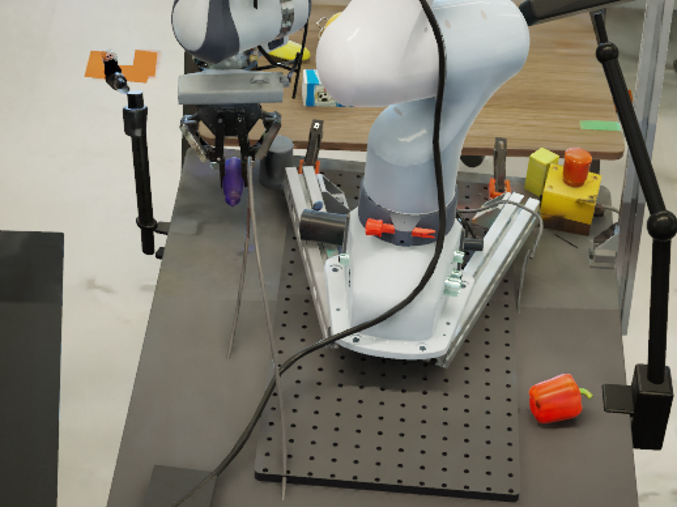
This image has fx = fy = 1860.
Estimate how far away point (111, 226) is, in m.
3.622
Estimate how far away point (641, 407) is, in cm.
225.1
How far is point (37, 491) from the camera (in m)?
2.085
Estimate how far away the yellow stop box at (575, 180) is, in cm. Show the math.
Physical size ~ 11.6 cm
Opposite edges: (566, 232), (582, 149)
Size in pixels = sqrt((582 - 566)**2 + (232 - 149)**2) = 85 px
Depth = focal length * physical size / size in pixels = 1860 * 11.6 / 85 = 253.8 cm
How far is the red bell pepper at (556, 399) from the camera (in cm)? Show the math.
Physical size ~ 7.0 cm
Opposite edges: (530, 409), (584, 389)
Size in pixels = sqrt((584 - 530)**2 + (409 - 389)**2) = 58 px
Depth = focal length * physical size / size in pixels = 1860 * 7.0 / 58 = 224.5 cm
